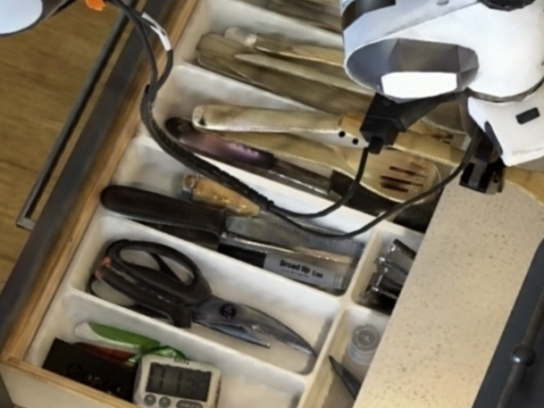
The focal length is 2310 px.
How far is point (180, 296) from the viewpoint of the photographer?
237.1cm

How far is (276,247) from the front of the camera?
2.400 meters

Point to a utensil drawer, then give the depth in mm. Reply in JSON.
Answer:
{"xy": [29, 290], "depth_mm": 2309}

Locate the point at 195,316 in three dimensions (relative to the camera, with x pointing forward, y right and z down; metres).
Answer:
(2.369, -0.079, 0.115)

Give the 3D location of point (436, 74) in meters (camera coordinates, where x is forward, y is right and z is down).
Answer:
(1.935, 0.138, -0.108)

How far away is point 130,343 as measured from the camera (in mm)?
2368

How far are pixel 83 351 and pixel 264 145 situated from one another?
288 mm

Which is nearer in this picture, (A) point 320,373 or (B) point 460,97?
(B) point 460,97

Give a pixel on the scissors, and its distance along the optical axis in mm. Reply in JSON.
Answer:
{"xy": [200, 300], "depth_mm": 2373}

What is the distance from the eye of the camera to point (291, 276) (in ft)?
7.849

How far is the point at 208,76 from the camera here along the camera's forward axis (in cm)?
245.8

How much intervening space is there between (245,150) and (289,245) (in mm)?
122

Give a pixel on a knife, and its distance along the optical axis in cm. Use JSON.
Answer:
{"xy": [161, 204], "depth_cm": 238.5}

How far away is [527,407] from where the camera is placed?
1.328m

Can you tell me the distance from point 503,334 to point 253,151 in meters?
1.124

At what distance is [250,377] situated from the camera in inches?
92.65

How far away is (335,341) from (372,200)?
0.156 metres

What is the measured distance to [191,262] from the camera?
238.4cm

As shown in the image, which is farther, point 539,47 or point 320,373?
point 320,373
